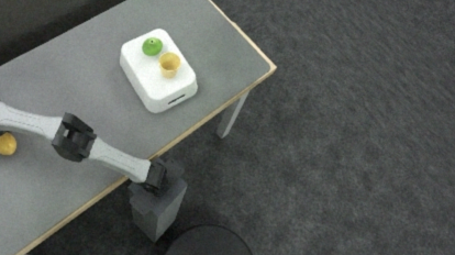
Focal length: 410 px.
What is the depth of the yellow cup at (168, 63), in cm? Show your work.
Real size: about 8.9 cm
Edges: (163, 76), (173, 52)
Size in the image = sqrt((173 - 163)^2 + (76 - 52)^2) = 26 px
Depth = focal length * real size / size in the image = 410 * 8.9 / 26 = 140.3 cm
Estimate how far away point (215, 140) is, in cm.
227.1
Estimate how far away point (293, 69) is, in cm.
257.4
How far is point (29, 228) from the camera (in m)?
1.224
